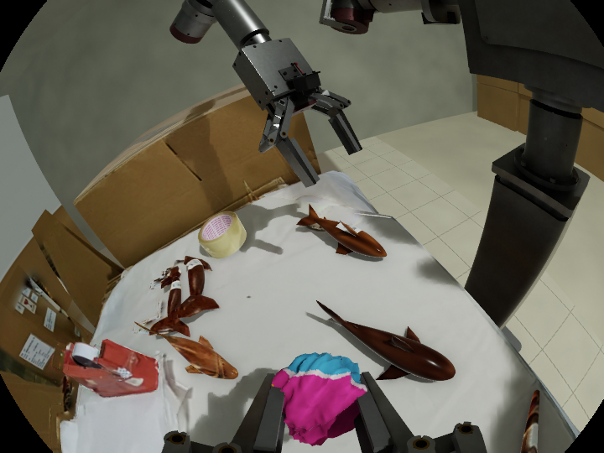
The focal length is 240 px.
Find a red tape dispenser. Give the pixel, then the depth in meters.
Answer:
(86, 361), 0.252 meters

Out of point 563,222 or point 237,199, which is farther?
point 237,199

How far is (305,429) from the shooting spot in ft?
0.293

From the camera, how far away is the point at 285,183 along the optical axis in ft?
2.167

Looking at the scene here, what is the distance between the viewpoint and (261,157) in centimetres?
59.7

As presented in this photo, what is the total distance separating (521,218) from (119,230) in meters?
0.949

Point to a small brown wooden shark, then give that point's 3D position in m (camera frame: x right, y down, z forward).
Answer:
[200, 352], at (-0.145, 0.178, 0.281)

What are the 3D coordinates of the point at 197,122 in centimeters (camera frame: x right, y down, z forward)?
(-25.3, -24.8, 49.5)

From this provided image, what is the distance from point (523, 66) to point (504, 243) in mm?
317

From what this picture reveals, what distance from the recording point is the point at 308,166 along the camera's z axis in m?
0.276

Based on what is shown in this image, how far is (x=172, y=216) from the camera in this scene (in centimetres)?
59.8

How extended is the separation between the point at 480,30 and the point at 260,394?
1.509ft

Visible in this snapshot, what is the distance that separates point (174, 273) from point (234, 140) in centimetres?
34.8

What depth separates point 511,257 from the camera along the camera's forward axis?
0.326 m

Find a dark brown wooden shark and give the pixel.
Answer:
[428,361]

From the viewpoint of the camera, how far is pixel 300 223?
46.3 centimetres

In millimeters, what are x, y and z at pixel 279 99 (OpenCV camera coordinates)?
(-28, -154, 258)

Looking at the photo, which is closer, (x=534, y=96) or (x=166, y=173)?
(x=534, y=96)

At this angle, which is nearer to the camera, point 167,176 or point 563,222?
point 563,222

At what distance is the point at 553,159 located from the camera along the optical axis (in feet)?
0.651
